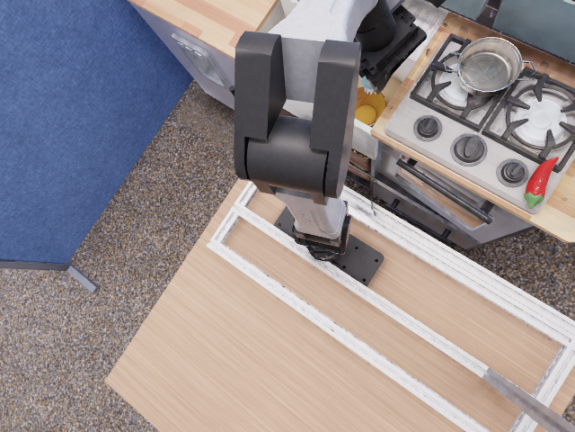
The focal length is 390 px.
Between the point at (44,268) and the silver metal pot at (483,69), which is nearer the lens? the silver metal pot at (483,69)
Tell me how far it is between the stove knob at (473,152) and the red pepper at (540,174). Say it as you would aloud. one hundred seven millimetres
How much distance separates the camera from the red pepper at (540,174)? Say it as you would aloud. six hundred nineteen millimetres
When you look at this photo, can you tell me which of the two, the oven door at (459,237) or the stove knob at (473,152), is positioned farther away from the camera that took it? the oven door
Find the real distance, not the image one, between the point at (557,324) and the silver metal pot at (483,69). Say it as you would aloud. four hundred thirty-two millimetres
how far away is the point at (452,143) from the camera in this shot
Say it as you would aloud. six hundred seventy-three millimetres
